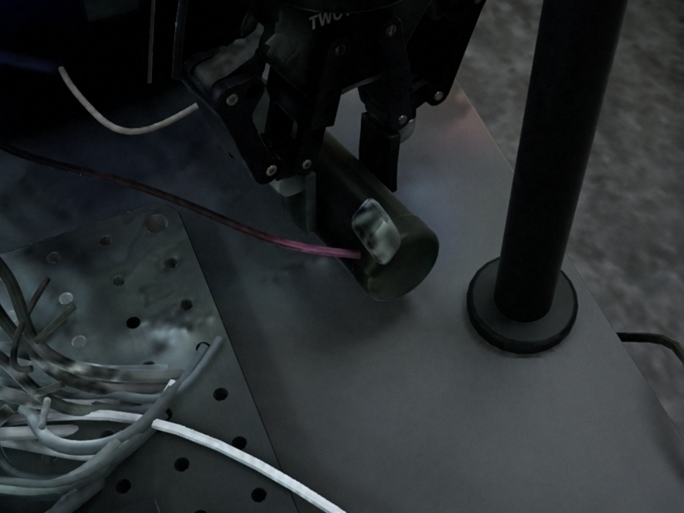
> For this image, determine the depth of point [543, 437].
48.9 cm
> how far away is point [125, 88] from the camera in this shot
60.3 cm
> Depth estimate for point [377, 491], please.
47.7 cm
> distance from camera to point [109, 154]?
59.1 cm
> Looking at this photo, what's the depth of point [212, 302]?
51.6 cm
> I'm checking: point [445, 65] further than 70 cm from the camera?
no
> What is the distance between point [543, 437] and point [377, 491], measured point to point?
7.7 cm
